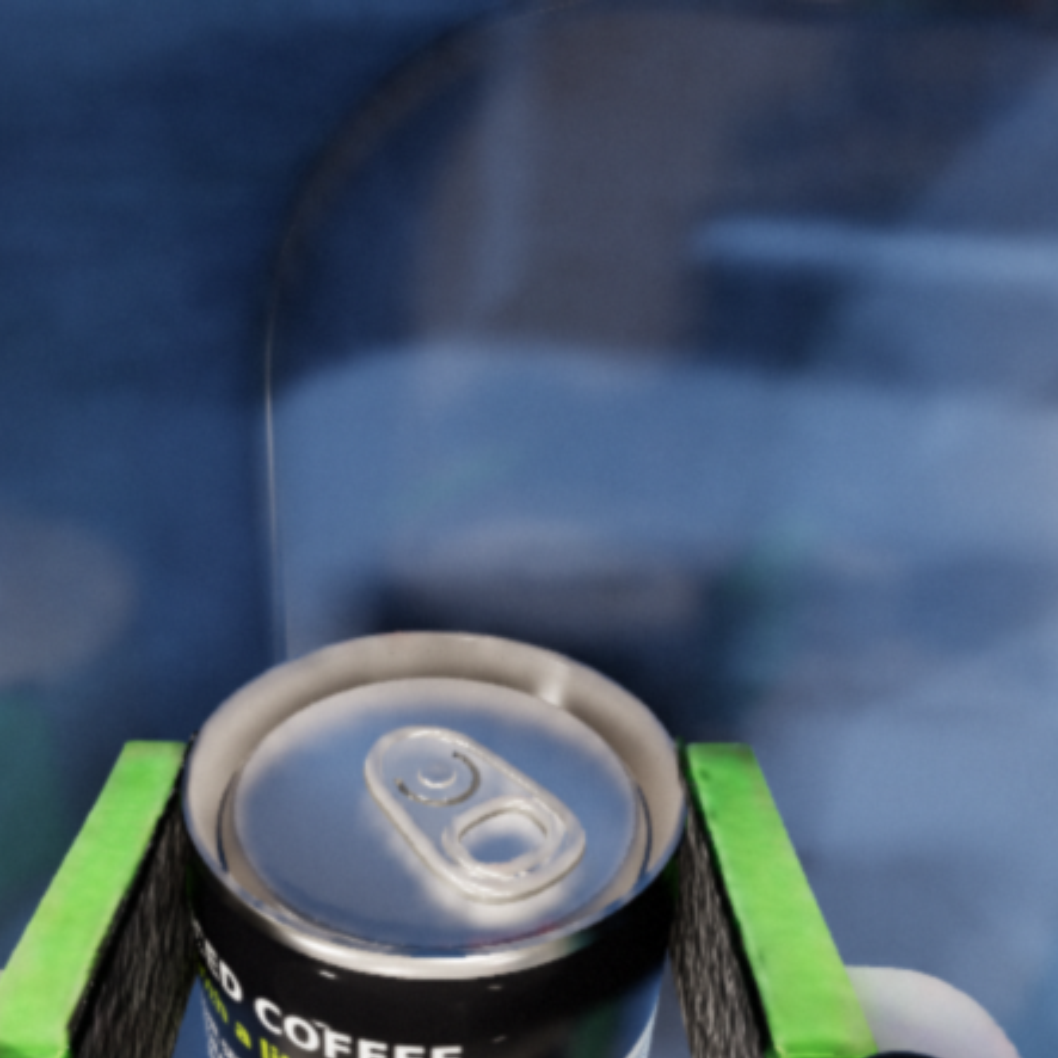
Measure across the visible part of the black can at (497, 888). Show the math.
Physical span ~ 4.7 cm
Endpoints: (186, 888), (678, 888)
Apparent span = 678 - 186 = 492 px
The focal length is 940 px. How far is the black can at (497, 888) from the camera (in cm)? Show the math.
Depth = focal length * physical span / apparent span = 940 * 4.7 / 492 = 9.0 cm
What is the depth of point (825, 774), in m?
0.117
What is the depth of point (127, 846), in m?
0.085
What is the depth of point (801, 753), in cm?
11.6
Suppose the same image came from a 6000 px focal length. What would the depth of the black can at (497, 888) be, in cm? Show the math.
Depth = focal length * physical span / apparent span = 6000 * 4.7 / 492 = 57.3 cm
